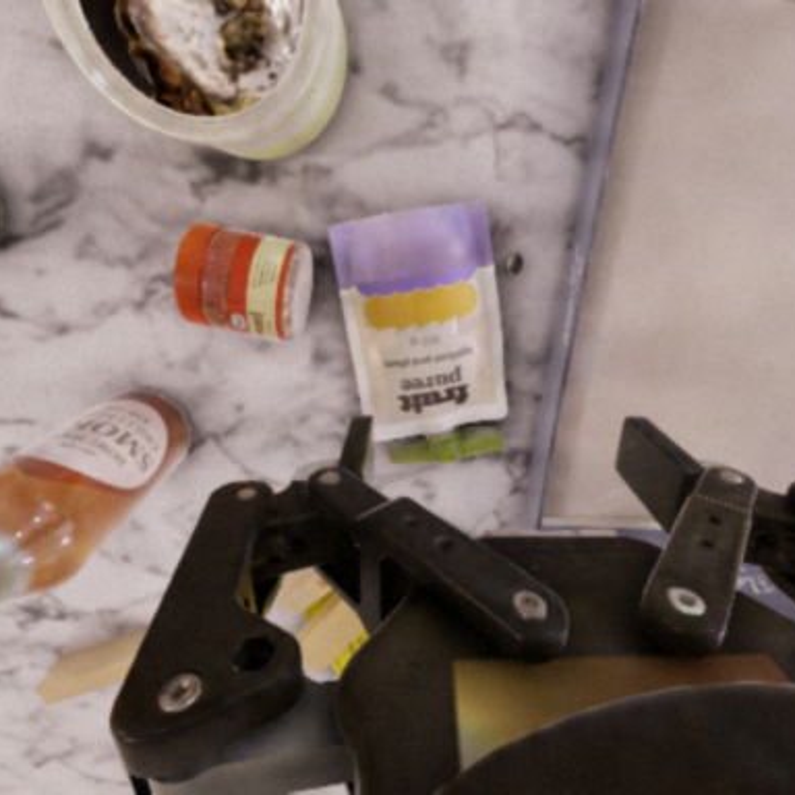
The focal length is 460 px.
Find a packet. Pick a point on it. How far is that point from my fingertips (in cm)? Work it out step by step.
Where the fingertips would meet: pixel (491, 424), depth ≈ 17.2 cm
Packet: pixel (410, 313), depth ≈ 21.0 cm
Forward = object depth − fingertip depth = 21.0 − 17.2 = 3.8 cm
Right of the fingertips ≈ -3.1 cm
Down from the fingertips ≈ -4.8 cm
Total distance = √(forward² + right² + down²) = √(3.8² + (-3.1)² + (-4.8)²) = 6.9 cm
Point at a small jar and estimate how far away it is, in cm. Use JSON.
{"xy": [259, 266], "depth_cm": 18.6}
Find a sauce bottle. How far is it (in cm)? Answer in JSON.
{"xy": [139, 442], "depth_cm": 21.0}
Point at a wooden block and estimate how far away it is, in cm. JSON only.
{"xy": [63, 686], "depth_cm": 28.3}
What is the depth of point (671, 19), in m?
0.199
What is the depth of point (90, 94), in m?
0.199
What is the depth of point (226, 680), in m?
0.063
